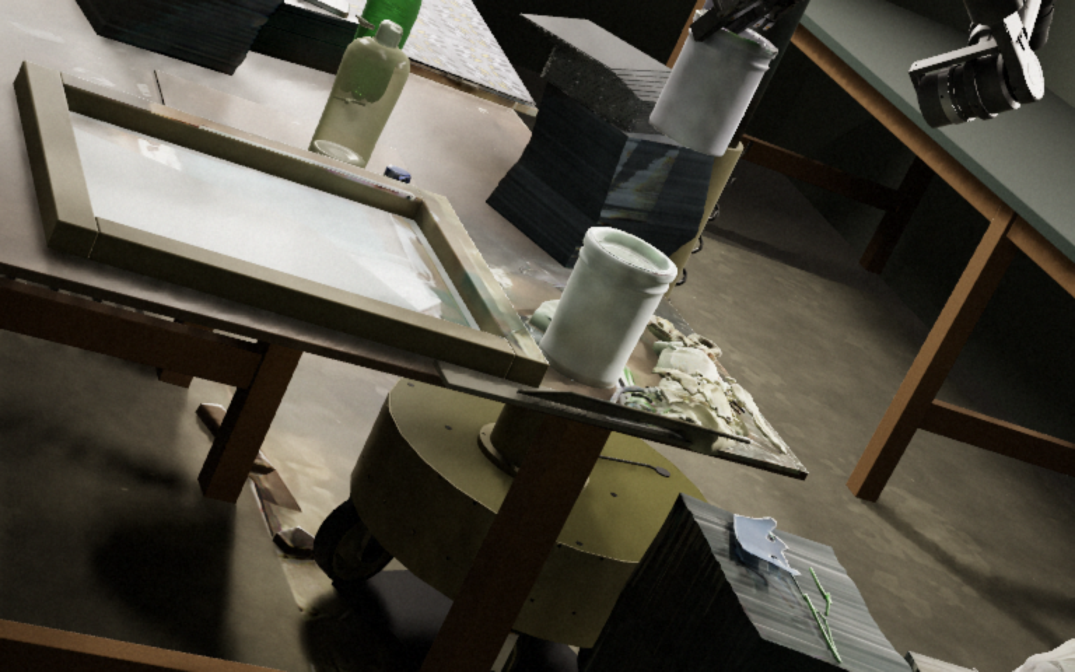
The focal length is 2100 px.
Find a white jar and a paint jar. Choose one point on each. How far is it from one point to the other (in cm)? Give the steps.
White jar: pixel (602, 305), depth ≈ 236.5 cm
Paint jar: pixel (729, 80), depth ≈ 255.7 cm
Offset in the image plane ≈ 32.1 cm
Depth offset = 255.7 − 236.5 = 19.2 cm
Distance = √(offset in the image plane² + depth offset²) = √(32.1² + 19.2²) = 37.4 cm
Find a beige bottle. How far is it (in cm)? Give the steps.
Pixel: (354, 116)
Edge pixels: (331, 90), (391, 112)
Apparent size = √((391 − 331)² + (112 − 90)²) = 64 px
Real size ≈ 8.0 cm
Distance from the camera = focal length × real size / apparent size = 2100 × 8.0 / 64 = 262.5 cm
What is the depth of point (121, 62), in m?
2.724
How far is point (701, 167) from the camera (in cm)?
285.4
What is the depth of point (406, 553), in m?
3.184
